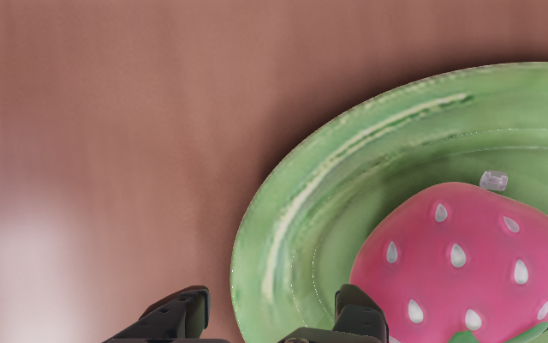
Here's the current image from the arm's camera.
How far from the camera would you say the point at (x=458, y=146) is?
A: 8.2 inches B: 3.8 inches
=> A
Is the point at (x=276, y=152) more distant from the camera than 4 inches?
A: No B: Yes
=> B
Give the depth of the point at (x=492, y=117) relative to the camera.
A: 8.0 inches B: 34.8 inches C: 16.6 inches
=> A
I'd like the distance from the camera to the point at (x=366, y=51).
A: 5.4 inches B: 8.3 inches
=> B
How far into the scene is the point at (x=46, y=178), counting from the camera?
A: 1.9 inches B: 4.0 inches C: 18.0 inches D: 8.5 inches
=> D
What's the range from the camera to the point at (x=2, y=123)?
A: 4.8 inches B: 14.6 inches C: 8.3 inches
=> C
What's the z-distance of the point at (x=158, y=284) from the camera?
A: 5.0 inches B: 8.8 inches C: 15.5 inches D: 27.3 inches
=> B
